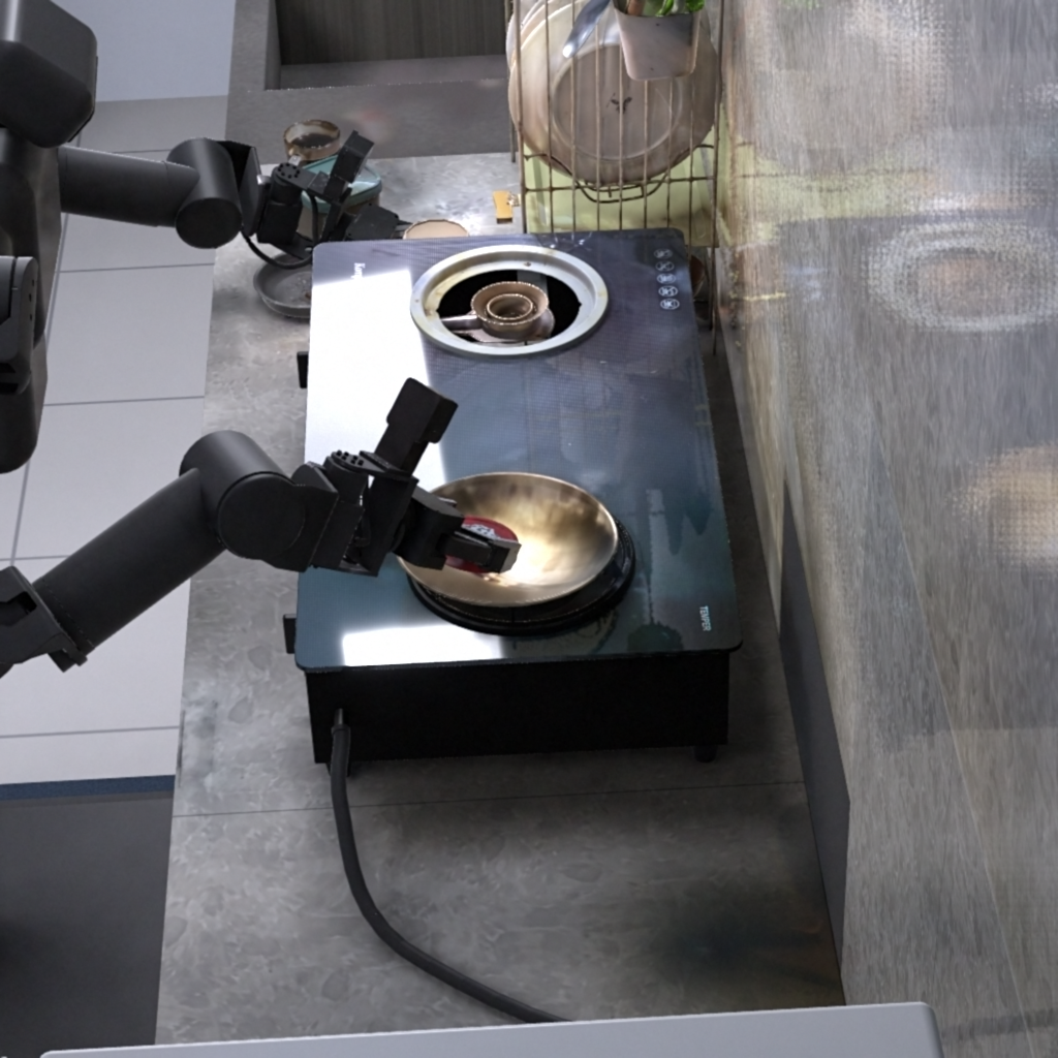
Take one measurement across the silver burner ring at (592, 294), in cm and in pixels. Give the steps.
True span ~ 21.2 cm
Edge pixels: (409, 302), (607, 302)
Apparent span = 607 - 409 = 198 px
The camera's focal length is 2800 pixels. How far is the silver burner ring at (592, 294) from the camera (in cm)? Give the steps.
Depth = focal length * true span / apparent span = 2800 * 21.2 / 198 = 299.8 cm
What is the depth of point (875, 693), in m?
2.13
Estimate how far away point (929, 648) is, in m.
1.87
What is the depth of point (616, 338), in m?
2.94
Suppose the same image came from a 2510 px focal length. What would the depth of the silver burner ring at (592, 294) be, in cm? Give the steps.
Depth = focal length * true span / apparent span = 2510 * 21.2 / 198 = 268.7 cm
